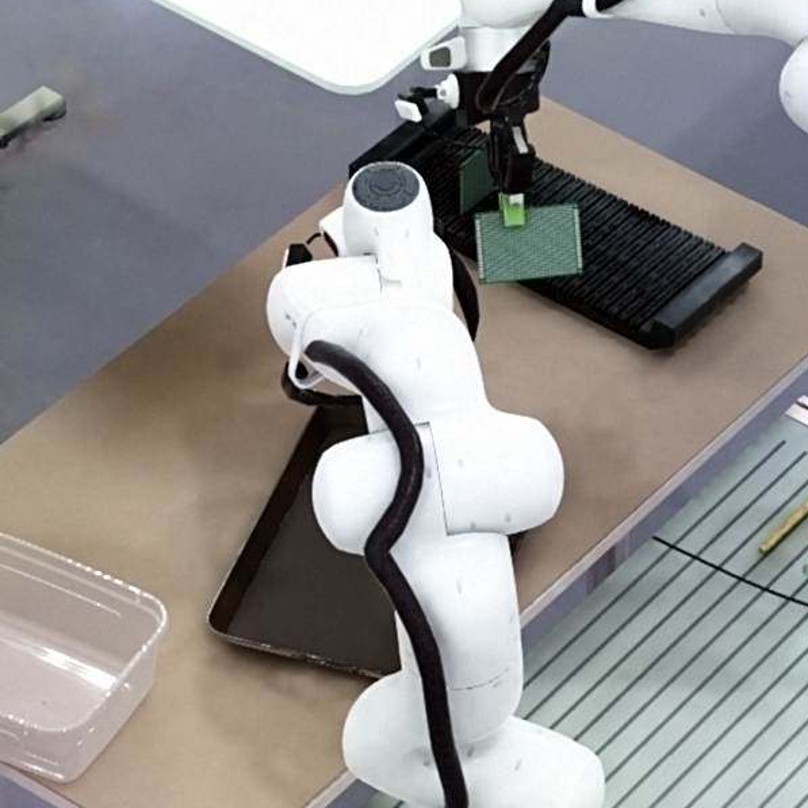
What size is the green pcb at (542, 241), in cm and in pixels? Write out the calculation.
Actual size ≈ 12.0 cm
Edge pixels: (476, 249), (580, 238)
Size in pixels = √((580 − 476)² + (249 − 238)²) = 105 px
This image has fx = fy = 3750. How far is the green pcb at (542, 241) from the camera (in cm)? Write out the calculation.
Distance from the camera = focal length × actual size / size in pixels = 3750 × 12.0 / 105 = 428.6 cm
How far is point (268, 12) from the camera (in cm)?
475.1
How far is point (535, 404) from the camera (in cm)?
422.7
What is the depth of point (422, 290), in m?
3.663
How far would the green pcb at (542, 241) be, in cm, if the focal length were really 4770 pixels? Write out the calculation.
Distance from the camera = focal length × actual size / size in pixels = 4770 × 12.0 / 105 = 545.1 cm
